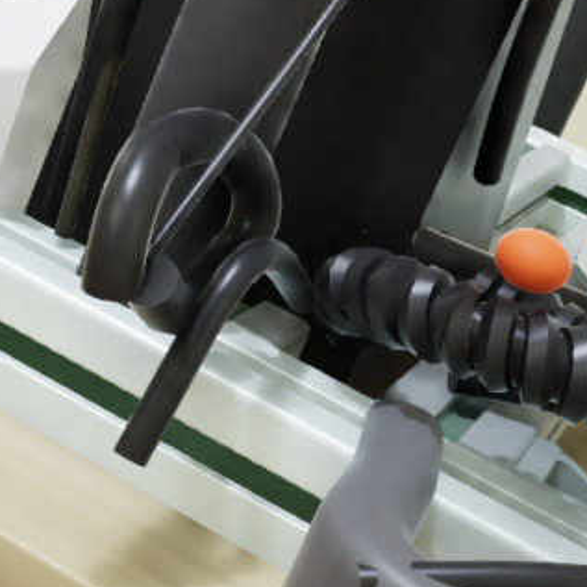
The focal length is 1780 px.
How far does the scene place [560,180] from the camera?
2.785ft

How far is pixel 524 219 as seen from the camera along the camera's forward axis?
2.614 ft

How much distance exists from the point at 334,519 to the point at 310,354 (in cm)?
12.3

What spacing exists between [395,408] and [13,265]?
0.098m

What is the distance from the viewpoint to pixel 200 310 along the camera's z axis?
373mm

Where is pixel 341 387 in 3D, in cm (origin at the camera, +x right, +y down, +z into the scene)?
(1.2, 2.3, 44.2)

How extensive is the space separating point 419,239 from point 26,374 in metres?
0.113

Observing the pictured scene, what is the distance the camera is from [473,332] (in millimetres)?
407

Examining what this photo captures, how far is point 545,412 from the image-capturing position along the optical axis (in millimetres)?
474

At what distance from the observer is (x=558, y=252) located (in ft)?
1.327

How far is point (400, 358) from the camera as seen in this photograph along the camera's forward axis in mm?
551

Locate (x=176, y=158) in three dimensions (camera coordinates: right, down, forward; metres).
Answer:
(-0.024, -0.027, 0.359)

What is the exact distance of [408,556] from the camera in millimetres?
353

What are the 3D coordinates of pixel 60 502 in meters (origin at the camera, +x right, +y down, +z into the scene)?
(-0.053, 0.047, 0.405)

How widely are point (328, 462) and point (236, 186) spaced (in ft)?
0.218

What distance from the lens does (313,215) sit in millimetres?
471

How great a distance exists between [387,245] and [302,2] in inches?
3.35
